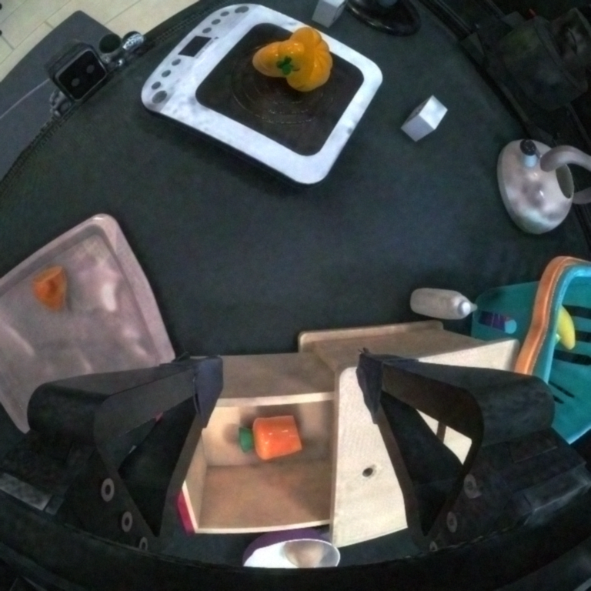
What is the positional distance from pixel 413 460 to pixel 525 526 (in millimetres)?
51

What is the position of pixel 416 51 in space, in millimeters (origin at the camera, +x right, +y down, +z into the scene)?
(147, -295, 261)

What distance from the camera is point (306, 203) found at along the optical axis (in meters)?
0.252

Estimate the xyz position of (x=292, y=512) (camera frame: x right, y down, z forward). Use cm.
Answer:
(-0.3, 16.1, 18.3)

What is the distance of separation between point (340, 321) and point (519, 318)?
0.161 m

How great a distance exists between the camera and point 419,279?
28.0cm

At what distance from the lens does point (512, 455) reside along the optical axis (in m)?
0.038

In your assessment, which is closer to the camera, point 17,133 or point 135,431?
point 135,431

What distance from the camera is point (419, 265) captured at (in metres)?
0.278

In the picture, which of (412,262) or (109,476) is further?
(412,262)

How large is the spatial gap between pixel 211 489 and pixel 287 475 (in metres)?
0.067

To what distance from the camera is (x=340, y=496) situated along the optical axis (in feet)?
0.528

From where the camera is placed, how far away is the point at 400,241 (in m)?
0.272

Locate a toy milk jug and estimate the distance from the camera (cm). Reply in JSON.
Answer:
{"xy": [445, 302], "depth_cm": 22.8}

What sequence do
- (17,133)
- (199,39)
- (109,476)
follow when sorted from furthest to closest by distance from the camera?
(17,133) → (199,39) → (109,476)

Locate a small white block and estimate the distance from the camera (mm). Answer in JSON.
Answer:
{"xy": [435, 111], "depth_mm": 230}

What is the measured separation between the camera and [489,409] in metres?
0.043

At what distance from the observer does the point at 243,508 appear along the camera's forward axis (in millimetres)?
187

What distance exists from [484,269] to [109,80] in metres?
0.447
